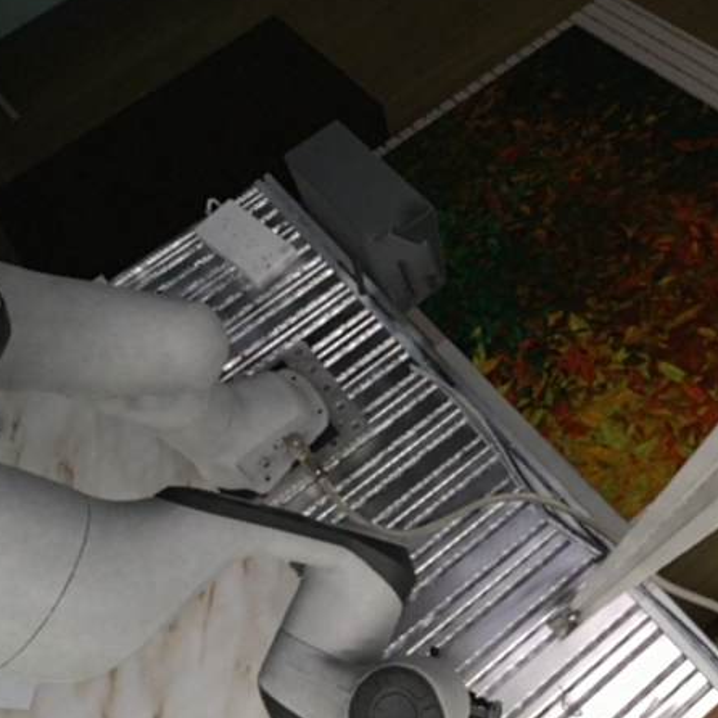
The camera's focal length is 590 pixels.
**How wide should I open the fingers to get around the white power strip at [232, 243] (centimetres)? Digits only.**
10.2

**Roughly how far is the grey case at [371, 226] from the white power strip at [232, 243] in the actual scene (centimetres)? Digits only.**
31.1

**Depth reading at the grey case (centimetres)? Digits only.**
99.3

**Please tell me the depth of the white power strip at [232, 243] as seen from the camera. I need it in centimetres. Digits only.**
113.7

